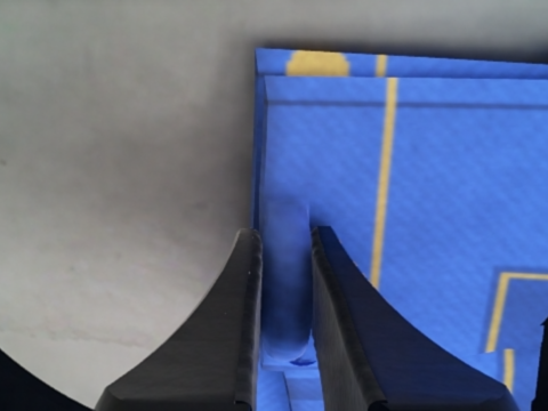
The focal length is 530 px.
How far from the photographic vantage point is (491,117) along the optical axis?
0.125 m

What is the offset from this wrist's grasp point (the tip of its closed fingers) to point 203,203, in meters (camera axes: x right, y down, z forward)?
(-0.023, -0.014, 0.010)

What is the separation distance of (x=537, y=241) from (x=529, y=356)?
0.035 m

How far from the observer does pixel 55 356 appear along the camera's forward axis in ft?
0.556

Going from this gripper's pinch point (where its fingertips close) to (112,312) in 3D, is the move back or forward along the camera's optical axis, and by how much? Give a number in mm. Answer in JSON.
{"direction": "forward", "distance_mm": 24}

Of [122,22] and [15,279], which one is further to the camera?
[15,279]

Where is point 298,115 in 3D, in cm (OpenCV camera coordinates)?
(0.6, -2.2, 12.8)

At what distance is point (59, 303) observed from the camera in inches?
6.35

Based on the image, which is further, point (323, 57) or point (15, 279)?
point (15, 279)

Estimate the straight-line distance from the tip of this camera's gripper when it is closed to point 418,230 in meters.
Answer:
0.035

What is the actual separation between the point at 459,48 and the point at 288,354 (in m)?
0.088

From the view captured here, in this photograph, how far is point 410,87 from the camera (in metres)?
0.125

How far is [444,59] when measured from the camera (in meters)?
0.126

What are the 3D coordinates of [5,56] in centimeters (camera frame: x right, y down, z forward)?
(-6.9, -3.8, 13.2)

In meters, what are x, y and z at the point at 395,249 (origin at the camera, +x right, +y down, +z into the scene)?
(0.032, 0.012, 0.139)

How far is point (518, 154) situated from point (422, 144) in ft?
0.075

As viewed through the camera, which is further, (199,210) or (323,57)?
(199,210)

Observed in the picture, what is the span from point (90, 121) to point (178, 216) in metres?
0.035

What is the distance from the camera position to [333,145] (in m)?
0.129

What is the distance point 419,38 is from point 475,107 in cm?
2.4

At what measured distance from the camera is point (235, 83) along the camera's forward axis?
0.137 meters

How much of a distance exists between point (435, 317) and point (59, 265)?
0.110 m

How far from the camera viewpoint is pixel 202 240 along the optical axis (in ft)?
0.506

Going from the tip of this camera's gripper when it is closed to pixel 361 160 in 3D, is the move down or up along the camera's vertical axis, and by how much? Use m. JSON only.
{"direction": "up", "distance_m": 0.024}

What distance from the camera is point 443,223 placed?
136 mm
